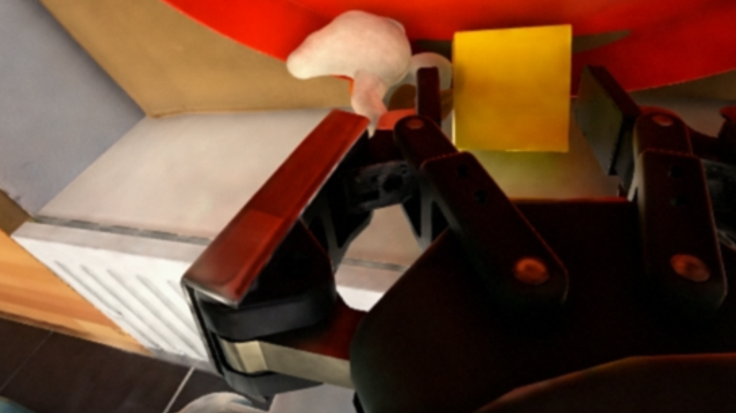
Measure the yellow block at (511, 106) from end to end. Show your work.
True size ≈ 4.1 cm
Edges: (511, 28), (511, 151)
Size in the image = 151 - 28 = 123 px
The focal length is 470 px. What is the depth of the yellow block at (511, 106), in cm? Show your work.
Depth = focal length * true size / size in the image = 470 * 4.1 / 123 = 15.7 cm
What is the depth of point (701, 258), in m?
0.077
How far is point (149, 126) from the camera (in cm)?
26.9
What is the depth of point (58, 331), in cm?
32.2
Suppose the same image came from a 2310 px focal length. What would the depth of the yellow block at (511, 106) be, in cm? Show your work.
Depth = focal length * true size / size in the image = 2310 * 4.1 / 123 = 77.0 cm
